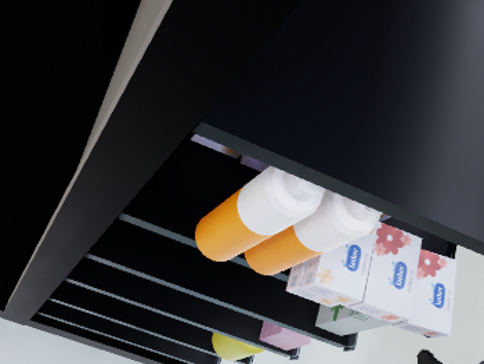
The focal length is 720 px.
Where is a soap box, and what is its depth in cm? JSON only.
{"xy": [401, 270], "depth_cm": 82.2}
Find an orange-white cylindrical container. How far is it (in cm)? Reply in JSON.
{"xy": [241, 231], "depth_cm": 71.0}
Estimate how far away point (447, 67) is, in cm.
64.9
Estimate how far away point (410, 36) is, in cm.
64.2
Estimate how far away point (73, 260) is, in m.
1.050
